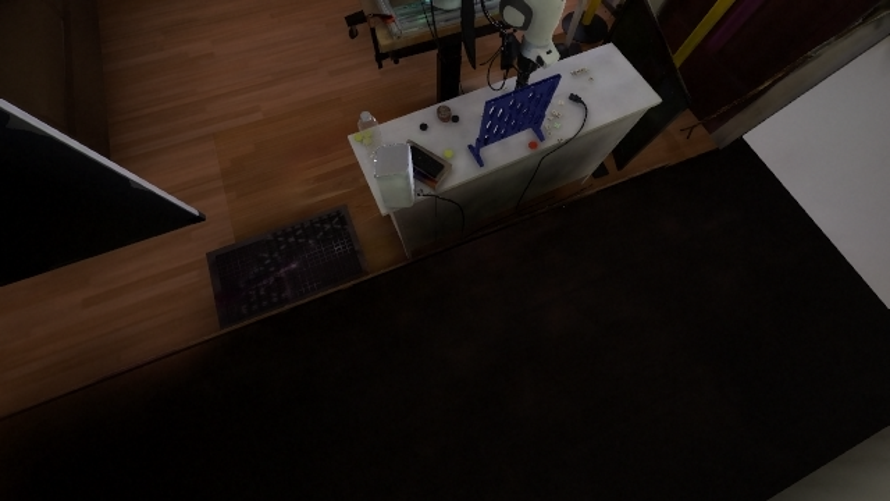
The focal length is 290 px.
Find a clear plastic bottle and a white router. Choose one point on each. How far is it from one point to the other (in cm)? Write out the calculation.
Clear plastic bottle: pixel (373, 137), depth: about 94.3 cm
White router: pixel (390, 185), depth: about 87.1 cm
Difference across the image: about 18.5 cm
Depth difference = 94.3 - 87.1 = 7.2 cm
Distance = sqrt(difference across the image^2 + depth difference^2) = sqrt(18.5^2 + 7.2^2) = 19.9 cm
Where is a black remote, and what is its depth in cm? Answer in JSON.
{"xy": [423, 159], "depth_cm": 101.2}
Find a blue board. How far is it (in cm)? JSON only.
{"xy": [544, 89], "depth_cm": 90.7}
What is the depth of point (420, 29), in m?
1.12
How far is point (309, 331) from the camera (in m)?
1.47
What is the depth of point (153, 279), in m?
1.53
